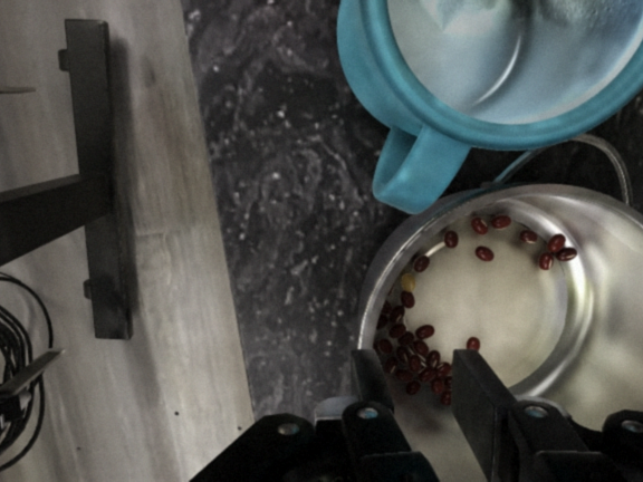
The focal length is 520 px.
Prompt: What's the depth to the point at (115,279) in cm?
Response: 102.3 centimetres.

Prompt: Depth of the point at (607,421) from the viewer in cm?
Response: 11.8 centimetres.

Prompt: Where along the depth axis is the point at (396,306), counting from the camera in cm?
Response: 23.4 centimetres.

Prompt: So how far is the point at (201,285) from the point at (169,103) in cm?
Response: 38.6 centimetres.

